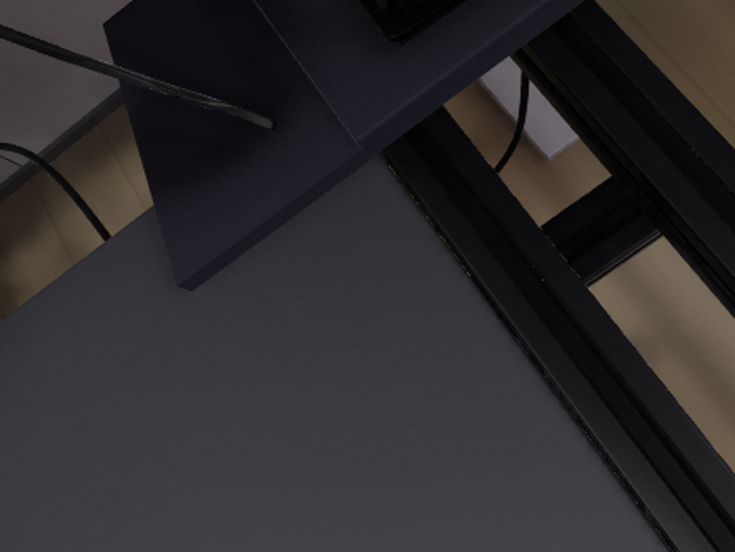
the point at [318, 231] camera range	27 centimeters.
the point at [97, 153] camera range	120 centimeters.
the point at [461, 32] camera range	24 centimeters.
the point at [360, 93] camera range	24 centimeters.
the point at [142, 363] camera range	28 centimeters.
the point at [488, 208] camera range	25 centimeters.
